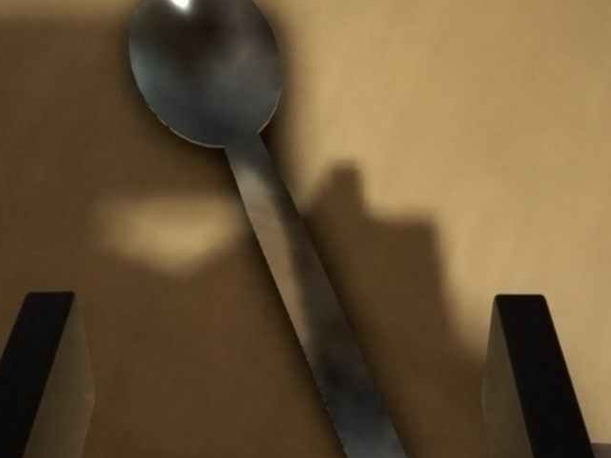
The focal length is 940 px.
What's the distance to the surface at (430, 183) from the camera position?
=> 23.3 cm
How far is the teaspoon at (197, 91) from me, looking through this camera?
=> 23.4 cm
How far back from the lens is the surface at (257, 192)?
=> 22.2 cm
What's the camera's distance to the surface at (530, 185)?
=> 23.4 cm
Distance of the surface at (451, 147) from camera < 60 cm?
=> yes
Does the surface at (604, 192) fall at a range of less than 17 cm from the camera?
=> no
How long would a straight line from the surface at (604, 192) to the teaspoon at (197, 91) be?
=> 10.4 cm
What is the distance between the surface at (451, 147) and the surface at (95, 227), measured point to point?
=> 9.0 cm
